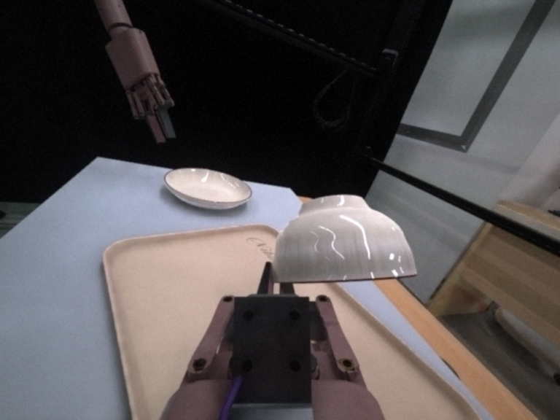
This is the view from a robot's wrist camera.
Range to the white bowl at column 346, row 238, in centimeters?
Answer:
Approx. 15.3 centimeters.
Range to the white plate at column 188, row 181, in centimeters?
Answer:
Approx. 54.7 centimeters.
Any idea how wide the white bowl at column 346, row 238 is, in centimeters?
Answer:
Approx. 9.4 centimeters.
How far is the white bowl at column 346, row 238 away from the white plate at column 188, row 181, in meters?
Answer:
Approx. 0.477 meters.
